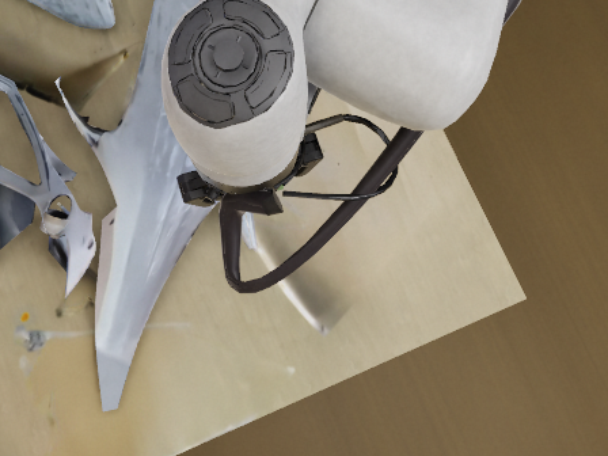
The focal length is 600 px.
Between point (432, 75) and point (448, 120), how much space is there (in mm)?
37

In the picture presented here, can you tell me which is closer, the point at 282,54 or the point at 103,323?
the point at 282,54

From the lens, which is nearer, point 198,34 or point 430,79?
point 198,34

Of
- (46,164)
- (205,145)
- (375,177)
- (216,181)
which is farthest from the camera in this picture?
(46,164)

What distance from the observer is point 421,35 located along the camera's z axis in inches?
13.84

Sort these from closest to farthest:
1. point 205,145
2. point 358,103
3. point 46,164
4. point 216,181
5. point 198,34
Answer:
point 198,34 → point 205,145 → point 358,103 → point 216,181 → point 46,164

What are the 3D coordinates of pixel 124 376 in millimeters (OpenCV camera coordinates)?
(-222, 184, 733)

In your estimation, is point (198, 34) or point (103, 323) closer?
point (198, 34)

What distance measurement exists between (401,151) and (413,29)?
0.406 feet

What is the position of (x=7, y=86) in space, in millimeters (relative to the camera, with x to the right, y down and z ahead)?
(-363, -174, 703)

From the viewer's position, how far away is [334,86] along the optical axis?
387 mm

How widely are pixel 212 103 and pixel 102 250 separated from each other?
1.519ft

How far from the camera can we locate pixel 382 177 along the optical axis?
47.1 centimetres

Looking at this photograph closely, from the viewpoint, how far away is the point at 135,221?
0.73 meters

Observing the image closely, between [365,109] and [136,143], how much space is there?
408 millimetres

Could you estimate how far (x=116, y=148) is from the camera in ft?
2.35

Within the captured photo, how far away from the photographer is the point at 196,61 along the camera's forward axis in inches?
12.32

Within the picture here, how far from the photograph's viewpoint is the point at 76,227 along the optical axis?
632 mm

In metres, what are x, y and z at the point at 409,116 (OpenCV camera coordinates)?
(0.065, -0.070, 0.382)

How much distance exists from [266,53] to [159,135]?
446 millimetres

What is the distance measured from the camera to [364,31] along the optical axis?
13.99 inches

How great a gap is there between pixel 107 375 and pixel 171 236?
187 millimetres

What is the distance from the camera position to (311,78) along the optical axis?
0.39 metres
